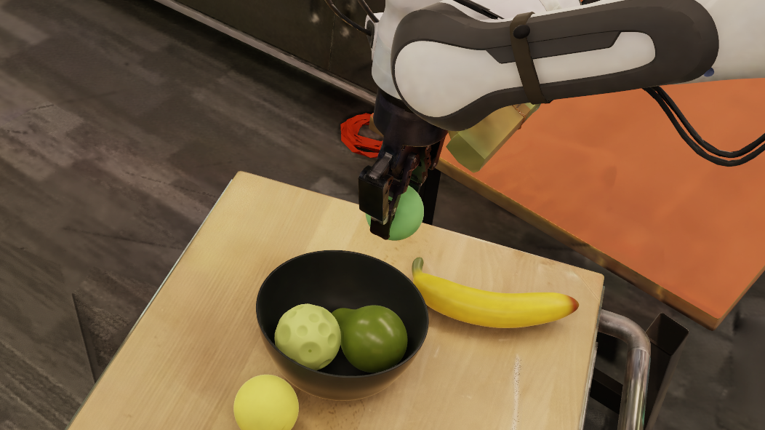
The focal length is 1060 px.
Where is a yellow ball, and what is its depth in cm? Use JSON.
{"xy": [259, 399], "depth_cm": 95.2}
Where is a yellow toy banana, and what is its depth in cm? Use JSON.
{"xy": [534, 313], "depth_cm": 110.0}
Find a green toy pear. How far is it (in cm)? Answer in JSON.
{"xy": [366, 327], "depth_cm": 102.1}
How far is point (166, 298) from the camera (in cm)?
111.8
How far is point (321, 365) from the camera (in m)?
1.030
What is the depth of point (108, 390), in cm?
101.5
